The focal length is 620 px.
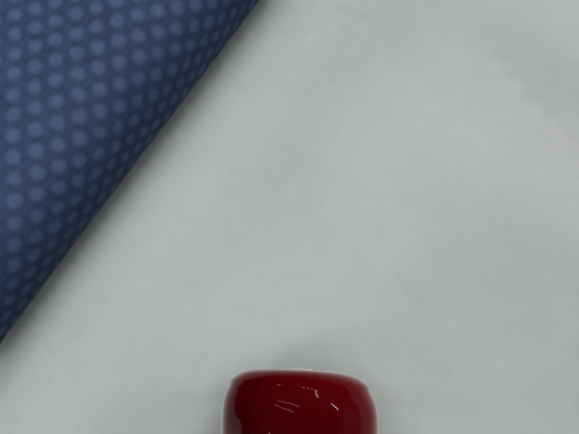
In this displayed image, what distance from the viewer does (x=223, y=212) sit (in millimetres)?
187

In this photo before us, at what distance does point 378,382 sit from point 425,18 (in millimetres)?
116

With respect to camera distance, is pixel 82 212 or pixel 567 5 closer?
pixel 82 212

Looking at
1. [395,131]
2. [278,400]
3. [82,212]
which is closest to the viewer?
[278,400]

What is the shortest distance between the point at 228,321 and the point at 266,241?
0.026 meters

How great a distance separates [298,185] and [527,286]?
0.073m

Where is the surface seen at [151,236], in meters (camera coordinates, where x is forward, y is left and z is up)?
(0.185, 0.041, -0.006)

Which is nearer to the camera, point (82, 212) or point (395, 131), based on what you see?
point (82, 212)

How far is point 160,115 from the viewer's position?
0.591ft

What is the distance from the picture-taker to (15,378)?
0.575 feet

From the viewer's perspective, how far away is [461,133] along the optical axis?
0.192 metres

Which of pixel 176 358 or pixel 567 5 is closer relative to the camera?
pixel 176 358

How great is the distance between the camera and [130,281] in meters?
0.182

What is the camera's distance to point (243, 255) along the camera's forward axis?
0.601ft

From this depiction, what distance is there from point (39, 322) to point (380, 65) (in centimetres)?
13.0

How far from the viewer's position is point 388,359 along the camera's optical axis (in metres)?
0.175

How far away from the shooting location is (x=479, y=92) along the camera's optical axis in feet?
0.640

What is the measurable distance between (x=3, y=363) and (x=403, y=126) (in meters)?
0.137

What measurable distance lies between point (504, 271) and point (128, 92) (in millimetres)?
117

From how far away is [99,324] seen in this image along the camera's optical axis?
0.587 ft

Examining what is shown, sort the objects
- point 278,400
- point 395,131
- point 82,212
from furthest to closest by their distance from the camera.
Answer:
point 395,131 → point 82,212 → point 278,400

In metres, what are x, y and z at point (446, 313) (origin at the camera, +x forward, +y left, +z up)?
(0.178, -0.045, -0.028)

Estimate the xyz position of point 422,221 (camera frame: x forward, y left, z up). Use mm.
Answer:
(185, -40, -1)
